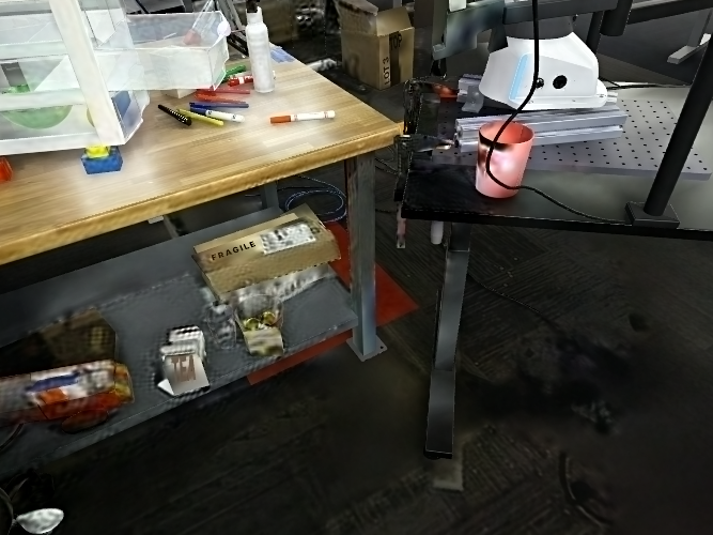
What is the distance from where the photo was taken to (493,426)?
4.577 feet

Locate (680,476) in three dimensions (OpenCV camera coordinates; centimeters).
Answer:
(79.5, 51.3, 127.3)

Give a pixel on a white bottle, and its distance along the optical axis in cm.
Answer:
[262,42], 117.2 cm

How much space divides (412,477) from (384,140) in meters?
0.815

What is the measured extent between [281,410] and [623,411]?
0.940 meters

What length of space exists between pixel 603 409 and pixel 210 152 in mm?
1212

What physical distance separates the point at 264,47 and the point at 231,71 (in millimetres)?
196

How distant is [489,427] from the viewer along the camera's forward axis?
1393 mm

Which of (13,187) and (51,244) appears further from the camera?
(13,187)

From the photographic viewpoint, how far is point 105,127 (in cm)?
91.8

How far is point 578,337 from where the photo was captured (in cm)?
162.8

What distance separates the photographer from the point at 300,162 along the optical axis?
3.307 ft

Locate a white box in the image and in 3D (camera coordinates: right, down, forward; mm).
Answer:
(181, 364), at (-421, 232, 1251)

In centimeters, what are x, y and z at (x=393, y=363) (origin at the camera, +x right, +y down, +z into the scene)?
(11.3, 28.9, 157.1)

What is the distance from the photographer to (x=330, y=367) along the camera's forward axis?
5.136 ft

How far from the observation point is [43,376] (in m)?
1.294

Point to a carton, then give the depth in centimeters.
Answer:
[236, 269], 148.8 centimeters

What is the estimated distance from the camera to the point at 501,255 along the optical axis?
1952mm

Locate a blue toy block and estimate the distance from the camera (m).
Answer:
(112,163), 0.962 m

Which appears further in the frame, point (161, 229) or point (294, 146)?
point (161, 229)
